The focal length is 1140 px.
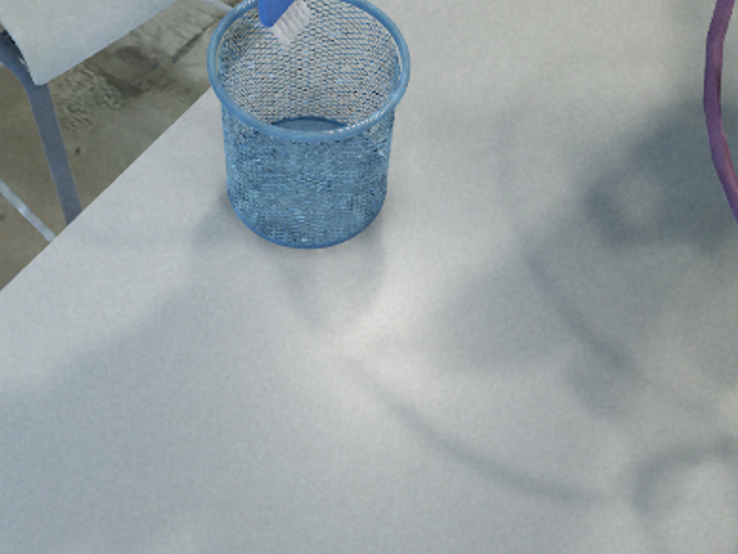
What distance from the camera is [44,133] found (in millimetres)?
1164

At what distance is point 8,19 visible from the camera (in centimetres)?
104.4

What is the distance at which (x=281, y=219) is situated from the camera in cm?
54.3

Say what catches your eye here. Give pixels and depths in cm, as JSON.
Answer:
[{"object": "blue mesh cup", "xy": [270, 217], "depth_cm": 56.9}, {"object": "blue brush", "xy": [283, 27], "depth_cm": 49.6}]

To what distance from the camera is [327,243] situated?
561 mm
